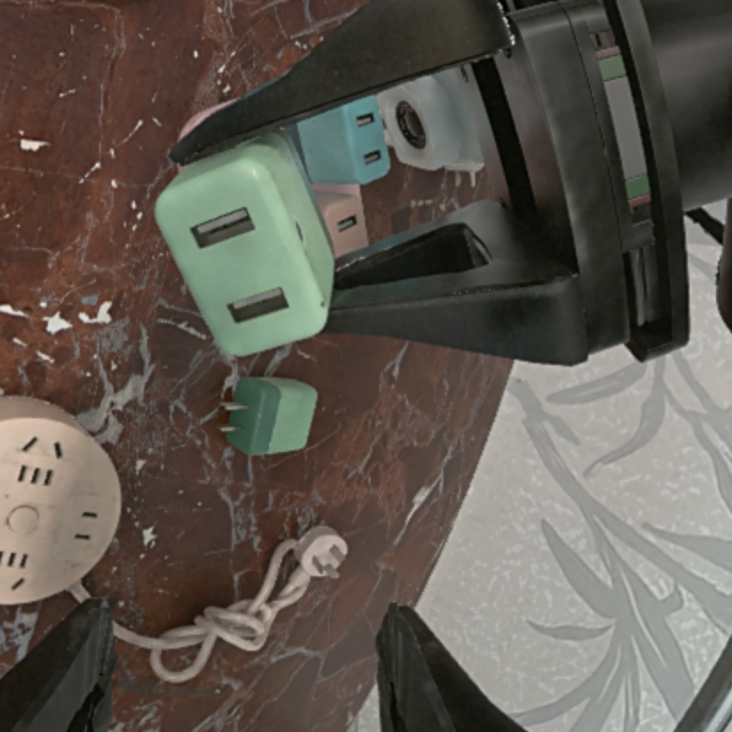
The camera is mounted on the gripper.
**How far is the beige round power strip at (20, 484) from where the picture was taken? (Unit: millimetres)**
199 mm.

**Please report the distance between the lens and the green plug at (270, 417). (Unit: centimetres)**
30.4 cm.

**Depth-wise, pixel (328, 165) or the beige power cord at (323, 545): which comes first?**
Pixel (328, 165).

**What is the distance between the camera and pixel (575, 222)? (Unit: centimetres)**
9.7 cm.

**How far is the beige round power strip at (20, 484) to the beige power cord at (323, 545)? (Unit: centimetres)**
23.1 cm.

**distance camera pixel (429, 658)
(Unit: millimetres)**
76 mm.

